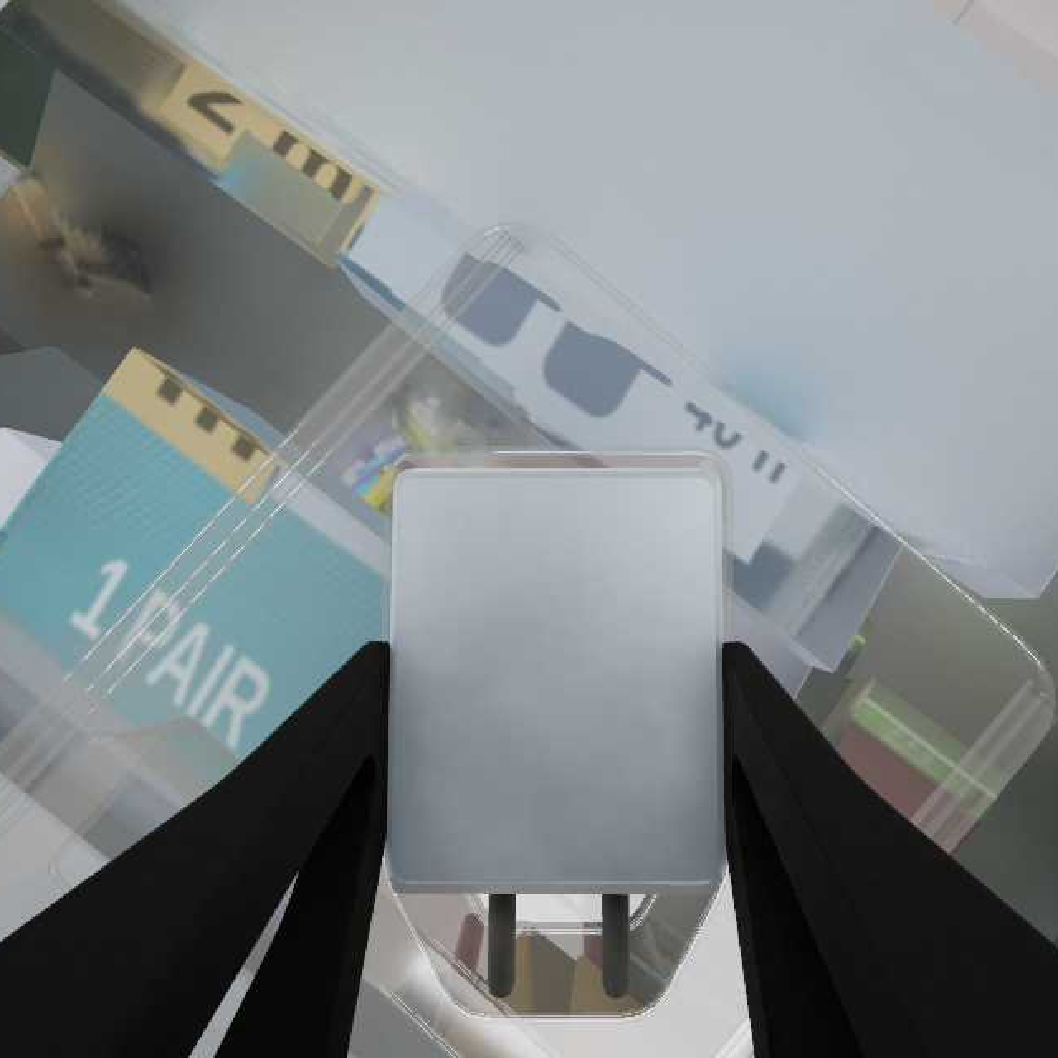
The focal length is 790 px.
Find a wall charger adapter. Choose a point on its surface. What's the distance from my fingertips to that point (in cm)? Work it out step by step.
Where the fingertips would meet: pixel (557, 673), depth ≈ 11.3 cm
Wall charger adapter: pixel (589, 576), depth ≈ 10.8 cm
Forward = object depth - fingertip depth = 10.8 - 11.3 = -0.5 cm
Right of the fingertips ≈ 0.5 cm
Down from the fingertips ≈ -1.4 cm
Straight-line distance = √(forward² + right² + down²) = √((-0.5)² + 0.5² + (-1.4)²) = 1.6 cm
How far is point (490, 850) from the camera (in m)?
0.105
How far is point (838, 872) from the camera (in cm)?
6.4
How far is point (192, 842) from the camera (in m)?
0.068
